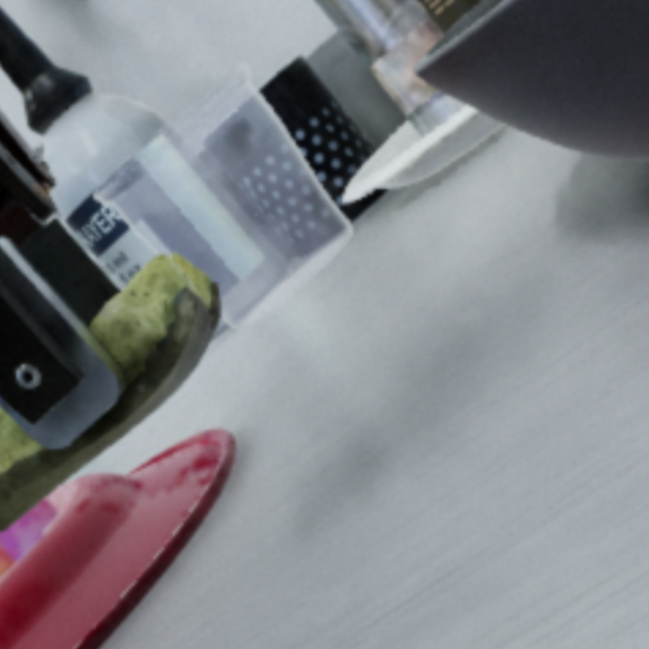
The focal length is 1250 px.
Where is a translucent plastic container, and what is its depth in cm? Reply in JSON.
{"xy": [223, 154], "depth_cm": 66.3}
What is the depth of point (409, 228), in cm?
56.5
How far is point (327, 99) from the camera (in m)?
0.767
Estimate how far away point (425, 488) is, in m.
0.238
